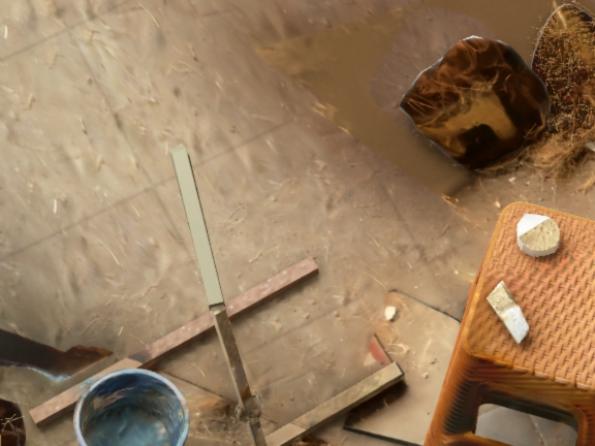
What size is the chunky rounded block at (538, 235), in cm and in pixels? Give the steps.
Actual size: about 7.2 cm
Endpoints: (516, 233), (559, 238)
Apparent size = sqrt((559 - 516)^2 + (238 - 233)^2) = 43 px
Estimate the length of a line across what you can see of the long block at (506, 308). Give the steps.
Actual size: about 9.6 cm
Endpoints: (494, 290), (525, 336)
Apparent size = sqrt((525 - 494)^2 + (336 - 290)^2) = 55 px
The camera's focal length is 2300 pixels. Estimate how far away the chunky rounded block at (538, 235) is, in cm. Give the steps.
Distance = focal length * actual size / apparent size = 2300 * 7.2 / 43 = 385.1 cm
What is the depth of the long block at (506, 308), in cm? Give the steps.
Distance = focal length * actual size / apparent size = 2300 * 9.6 / 55 = 401.5 cm
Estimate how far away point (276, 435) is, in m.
4.29
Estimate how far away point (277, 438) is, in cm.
429.3
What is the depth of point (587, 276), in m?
3.83
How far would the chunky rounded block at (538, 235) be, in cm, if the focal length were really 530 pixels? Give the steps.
Distance = focal length * actual size / apparent size = 530 * 7.2 / 43 = 88.7 cm
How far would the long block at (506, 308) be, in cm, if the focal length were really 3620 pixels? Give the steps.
Distance = focal length * actual size / apparent size = 3620 * 9.6 / 55 = 631.9 cm
